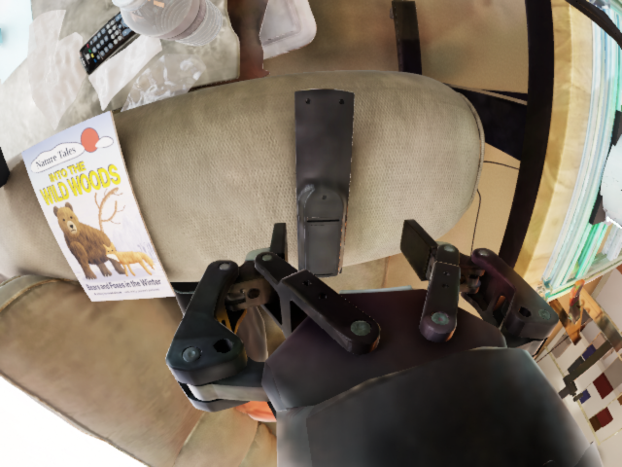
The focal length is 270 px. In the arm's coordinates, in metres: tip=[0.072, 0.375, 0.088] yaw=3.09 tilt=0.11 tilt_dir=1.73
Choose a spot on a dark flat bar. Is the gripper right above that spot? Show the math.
Dark flat bar: pixel (323, 151)
Spot straight below the gripper: (327, 181)
Error right in the picture ≈ -0.004 m
Error up in the picture ≈ 0.027 m
Picture right, in the arm's axes = (cos(yaw), sin(yaw)) = (cos(3.09), sin(3.09)) = (-0.999, 0.052)
Picture up, in the arm's axes = (-sin(yaw), cos(yaw)) = (-0.052, -0.999)
Move = error right × picture right + error up × picture up = -0.004 × (-0.999, 0.052) + 0.027 × (-0.052, -0.999) = (0.003, -0.027) m
Goal = tip + move = (0.072, 0.375) + (0.003, -0.027) = (0.075, 0.348) m
Distance to move = √(0.003² + (-0.027)²) = 0.027 m
Lined up (within 0.02 m)? 0.027 ≥ 0.02, so no
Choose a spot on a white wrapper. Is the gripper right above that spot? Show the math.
White wrapper: pixel (132, 62)
Spot straight below the gripper: (327, 181)
Error right in the picture ≈ -0.245 m
Error up in the picture ≈ 0.140 m
Picture right, in the arm's axes = (cos(yaw), sin(yaw)) = (cos(3.09), sin(3.09)) = (-0.999, 0.052)
Picture up, in the arm's axes = (-sin(yaw), cos(yaw)) = (-0.052, -0.999)
Move = error right × picture right + error up × picture up = -0.245 × (-0.999, 0.052) + 0.140 × (-0.052, -0.999) = (0.237, -0.153) m
Goal = tip + move = (0.072, 0.375) + (0.237, -0.153) = (0.309, 0.222) m
Distance to move = √(0.237² + (-0.153)²) = 0.282 m
Lined up (within 0.02 m)? 0.282 ≥ 0.02, so no
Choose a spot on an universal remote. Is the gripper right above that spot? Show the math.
Universal remote: pixel (112, 32)
Spot straight below the gripper: (327, 181)
Error right in the picture ≈ -0.271 m
Error up in the picture ≈ 0.191 m
Picture right, in the arm's axes = (cos(yaw), sin(yaw)) = (cos(3.09), sin(3.09)) = (-0.999, 0.052)
Picture up, in the arm's axes = (-sin(yaw), cos(yaw)) = (-0.052, -0.999)
Move = error right × picture right + error up × picture up = -0.271 × (-0.999, 0.052) + 0.191 × (-0.052, -0.999) = (0.261, -0.205) m
Goal = tip + move = (0.072, 0.375) + (0.261, -0.205) = (0.333, 0.170) m
Distance to move = √(0.261² + (-0.205)²) = 0.332 m
Lined up (within 0.02 m)? 0.332 ≥ 0.02, so no
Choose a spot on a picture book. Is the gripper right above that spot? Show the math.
Picture book: pixel (85, 217)
Spot straight below the gripper: (327, 181)
Error right in the picture ≈ -0.274 m
Error up in the picture ≈ -0.025 m
Picture right, in the arm's axes = (cos(yaw), sin(yaw)) = (cos(3.09), sin(3.09)) = (-0.999, 0.052)
Picture up, in the arm's axes = (-sin(yaw), cos(yaw)) = (-0.052, -0.999)
Move = error right × picture right + error up × picture up = -0.274 × (-0.999, 0.052) + (-0.025) × (-0.052, -0.999) = (0.275, 0.011) m
Goal = tip + move = (0.072, 0.375) + (0.275, 0.011) = (0.347, 0.386) m
Distance to move = √(0.275² + 0.011²) = 0.275 m
Lined up (within 0.02 m)? 0.275 ≥ 0.02, so no
